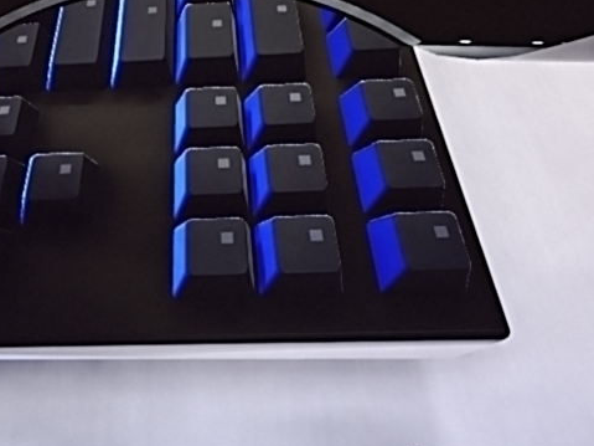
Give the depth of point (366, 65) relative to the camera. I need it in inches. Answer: 5.7 in
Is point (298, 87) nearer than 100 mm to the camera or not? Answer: no
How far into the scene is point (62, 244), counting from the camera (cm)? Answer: 11.6 cm
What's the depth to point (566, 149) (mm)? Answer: 202 mm
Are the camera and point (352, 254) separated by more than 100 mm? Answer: yes
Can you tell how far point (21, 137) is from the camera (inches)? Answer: 4.7 in
